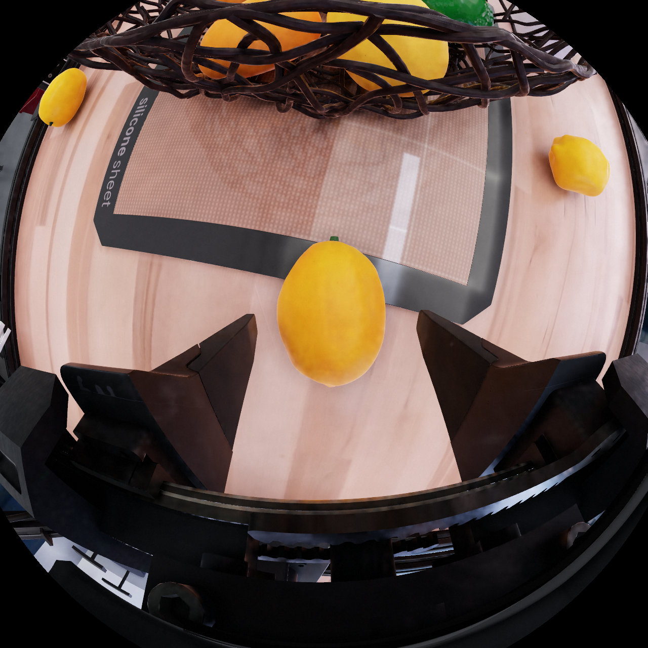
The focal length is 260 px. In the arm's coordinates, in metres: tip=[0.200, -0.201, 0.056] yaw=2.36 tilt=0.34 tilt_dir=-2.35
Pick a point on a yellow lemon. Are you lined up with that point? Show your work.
Yellow lemon: at (569, 169)
Spot straight below the gripper: (333, 312)
Error right in the picture ≈ 0.173 m
Error up in the picture ≈ 0.111 m
Picture right, in the arm's axes = (cos(yaw), sin(yaw)) = (cos(2.36), sin(2.36)) = (-0.710, 0.704)
Picture up, in the arm's axes = (-sin(yaw), cos(yaw)) = (-0.704, -0.710)
Move = error right × picture right + error up × picture up = 0.173 × (-0.710, 0.704) + 0.111 × (-0.704, -0.710) = (-0.201, 0.043) m
Target = tip + move = (0.200, -0.201) + (-0.201, 0.043) = (-0.001, -0.158) m
Distance to move = √((-0.201)² + 0.043²) = 0.206 m
Lined up (within 0.02 m)? 0.206 ≥ 0.02, so no
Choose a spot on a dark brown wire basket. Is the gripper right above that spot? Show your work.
Dark brown wire basket: at (320, 99)
Spot straight below the gripper: (333, 312)
Error right in the picture ≈ -0.006 m
Error up in the picture ≈ 0.132 m
Picture right, in the arm's axes = (cos(yaw), sin(yaw)) = (cos(2.36), sin(2.36)) = (-0.710, 0.704)
Picture up, in the arm's axes = (-sin(yaw), cos(yaw)) = (-0.704, -0.710)
Move = error right × picture right + error up × picture up = -0.006 × (-0.710, 0.704) + 0.132 × (-0.704, -0.710) = (-0.089, -0.098) m
Target = tip + move = (0.200, -0.201) + (-0.089, -0.098) = (0.111, -0.299) m
Distance to move = √((-0.089)² + (-0.098)²) = 0.132 m
Lined up (within 0.02 m)? 0.132 ≥ 0.02, so no
